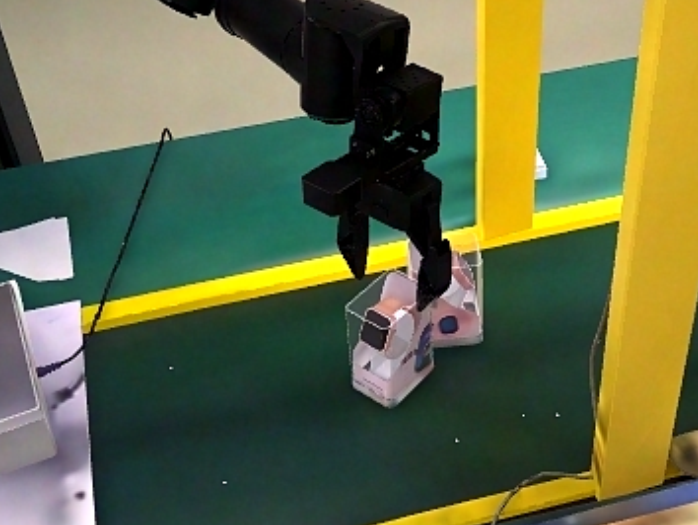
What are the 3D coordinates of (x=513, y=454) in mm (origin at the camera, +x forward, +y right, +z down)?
(1191, 187, 218)

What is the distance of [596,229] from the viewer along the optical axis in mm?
1467

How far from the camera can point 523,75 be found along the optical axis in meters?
1.283

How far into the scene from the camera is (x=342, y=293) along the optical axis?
4.631ft

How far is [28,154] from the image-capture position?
5.778 ft

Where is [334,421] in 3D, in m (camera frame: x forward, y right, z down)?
(1.249, -0.017, 0.187)

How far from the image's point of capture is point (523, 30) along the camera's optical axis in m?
1.241

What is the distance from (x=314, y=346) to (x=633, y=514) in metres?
0.452

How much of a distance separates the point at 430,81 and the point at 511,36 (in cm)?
23.8

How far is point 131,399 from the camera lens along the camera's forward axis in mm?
1301

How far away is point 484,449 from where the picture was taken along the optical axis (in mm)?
1200

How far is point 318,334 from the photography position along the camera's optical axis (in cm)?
135.7

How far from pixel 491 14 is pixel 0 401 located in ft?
2.294

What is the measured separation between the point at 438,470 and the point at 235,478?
0.750 feet

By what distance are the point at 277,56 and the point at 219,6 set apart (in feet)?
0.405

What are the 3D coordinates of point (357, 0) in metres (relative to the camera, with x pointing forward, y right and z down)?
(1.074, 0.009, -0.270)

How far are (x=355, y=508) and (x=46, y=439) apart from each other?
35.1 cm

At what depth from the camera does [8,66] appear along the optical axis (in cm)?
168.0
